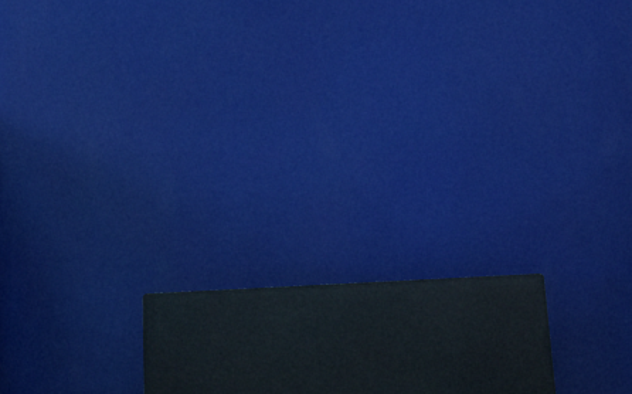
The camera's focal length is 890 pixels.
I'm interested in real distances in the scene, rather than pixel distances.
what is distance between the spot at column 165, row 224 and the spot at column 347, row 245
around 13 millimetres
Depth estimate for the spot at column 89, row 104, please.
around 66 millimetres
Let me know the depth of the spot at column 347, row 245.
around 64 millimetres
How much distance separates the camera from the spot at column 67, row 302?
around 63 millimetres
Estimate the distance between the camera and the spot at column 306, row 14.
around 67 millimetres
